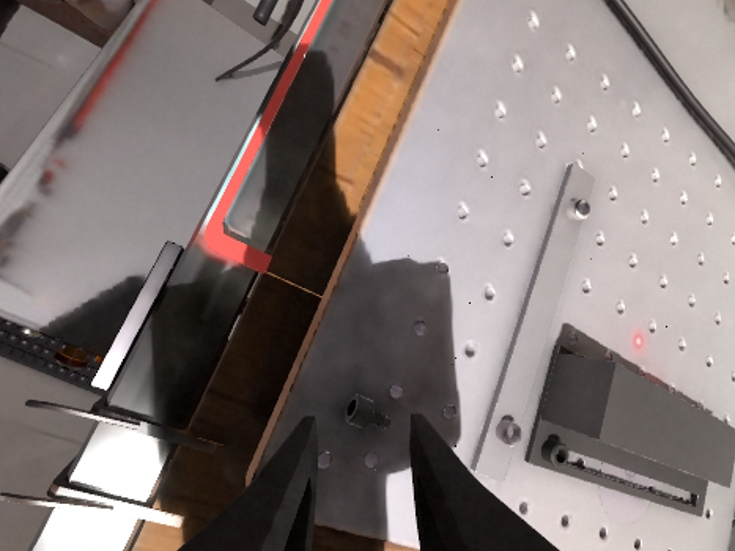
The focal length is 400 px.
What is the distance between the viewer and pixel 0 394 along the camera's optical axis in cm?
73.0

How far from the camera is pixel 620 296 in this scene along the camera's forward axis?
0.20m

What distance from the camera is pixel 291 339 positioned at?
15.0cm

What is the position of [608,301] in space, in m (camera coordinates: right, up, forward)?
(0.117, -0.013, 0.192)

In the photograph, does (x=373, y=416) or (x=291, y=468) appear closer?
(x=291, y=468)

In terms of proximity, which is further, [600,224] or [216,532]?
[600,224]

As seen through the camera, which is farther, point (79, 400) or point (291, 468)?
point (79, 400)

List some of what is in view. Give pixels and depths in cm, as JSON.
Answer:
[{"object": "black angle bracket", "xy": [603, 403], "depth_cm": 14.6}, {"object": "red strip", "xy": [211, 238], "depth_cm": 13.6}, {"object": "silver strip", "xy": [535, 336], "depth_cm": 16.8}]

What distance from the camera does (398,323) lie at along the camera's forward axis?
0.492ft

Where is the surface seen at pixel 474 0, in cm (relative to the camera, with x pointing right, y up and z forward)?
(4.7, 11.9, 17.1)

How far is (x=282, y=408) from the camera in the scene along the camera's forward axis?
0.436 feet

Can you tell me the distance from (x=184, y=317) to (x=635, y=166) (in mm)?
224

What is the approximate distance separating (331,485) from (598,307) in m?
0.14

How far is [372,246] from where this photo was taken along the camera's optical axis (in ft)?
0.48

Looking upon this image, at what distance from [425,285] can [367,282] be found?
2.4cm

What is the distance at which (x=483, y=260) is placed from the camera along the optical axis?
16.6 cm

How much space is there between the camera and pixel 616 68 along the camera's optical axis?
7.98 inches

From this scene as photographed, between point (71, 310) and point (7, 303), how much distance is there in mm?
59
